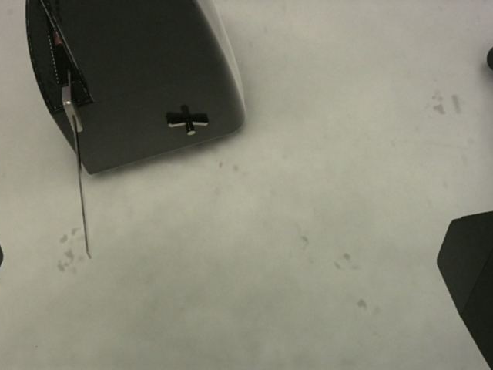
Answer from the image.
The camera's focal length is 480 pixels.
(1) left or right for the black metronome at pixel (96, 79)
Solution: left
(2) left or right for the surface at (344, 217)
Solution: right
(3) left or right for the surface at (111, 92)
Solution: left
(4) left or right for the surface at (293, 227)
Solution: right
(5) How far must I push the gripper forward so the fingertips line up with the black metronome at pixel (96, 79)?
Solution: approximately 12.5 cm
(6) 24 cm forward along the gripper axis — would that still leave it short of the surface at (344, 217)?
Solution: no
